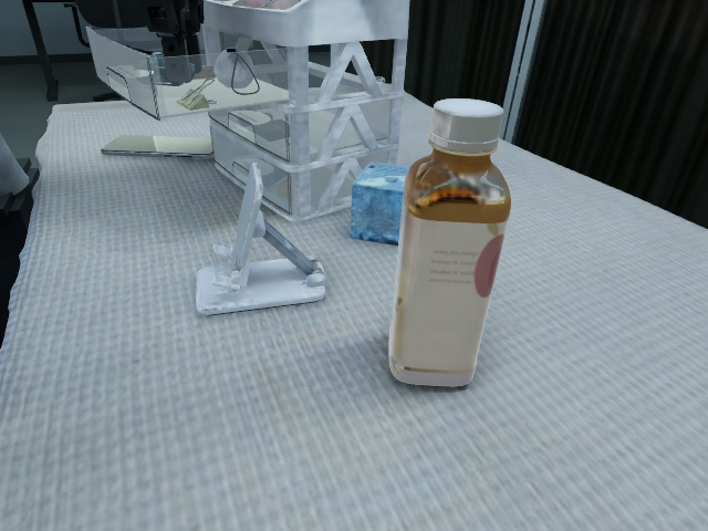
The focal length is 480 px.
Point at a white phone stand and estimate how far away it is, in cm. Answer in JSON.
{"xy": [284, 281], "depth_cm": 42.6}
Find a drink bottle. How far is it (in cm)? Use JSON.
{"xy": [444, 336], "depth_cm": 30.9}
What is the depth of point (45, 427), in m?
0.30
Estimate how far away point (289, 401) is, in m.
0.32
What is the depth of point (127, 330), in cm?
37.7
